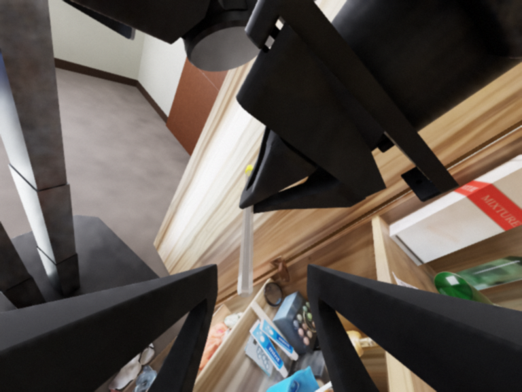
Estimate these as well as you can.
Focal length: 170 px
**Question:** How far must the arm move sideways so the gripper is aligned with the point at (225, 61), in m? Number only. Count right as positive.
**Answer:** -0.059

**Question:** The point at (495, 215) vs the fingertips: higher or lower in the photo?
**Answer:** Higher

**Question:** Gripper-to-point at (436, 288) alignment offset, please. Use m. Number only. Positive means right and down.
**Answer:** [+0.274, +0.126]

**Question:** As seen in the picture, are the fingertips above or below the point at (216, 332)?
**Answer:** Above

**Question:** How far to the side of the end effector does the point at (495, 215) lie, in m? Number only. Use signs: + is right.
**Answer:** +0.318

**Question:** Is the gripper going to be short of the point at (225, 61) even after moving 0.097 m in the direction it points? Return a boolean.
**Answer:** True

